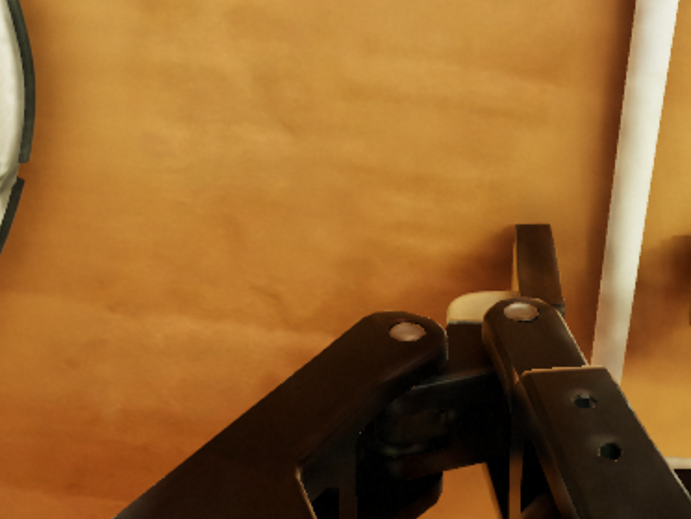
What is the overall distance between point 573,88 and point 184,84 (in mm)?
71

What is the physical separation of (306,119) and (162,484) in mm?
81

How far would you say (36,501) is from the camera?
23.1 cm

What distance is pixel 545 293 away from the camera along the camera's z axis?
135mm

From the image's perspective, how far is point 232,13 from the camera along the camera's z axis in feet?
0.482

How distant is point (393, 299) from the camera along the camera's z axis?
180mm

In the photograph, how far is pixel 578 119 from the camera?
0.150 meters

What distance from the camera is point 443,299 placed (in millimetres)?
179

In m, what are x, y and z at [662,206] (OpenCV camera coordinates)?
(0.062, -0.010, 0.158)

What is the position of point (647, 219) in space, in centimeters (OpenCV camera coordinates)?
(6.0, -0.8, 16.1)

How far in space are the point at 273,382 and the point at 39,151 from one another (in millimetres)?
70

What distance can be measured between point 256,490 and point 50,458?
0.144 meters

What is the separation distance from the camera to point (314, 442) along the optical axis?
0.327 feet

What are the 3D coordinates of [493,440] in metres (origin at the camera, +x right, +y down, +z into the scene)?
(0.022, 0.026, 0.125)

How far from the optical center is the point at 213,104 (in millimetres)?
158

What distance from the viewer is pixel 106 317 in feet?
0.631
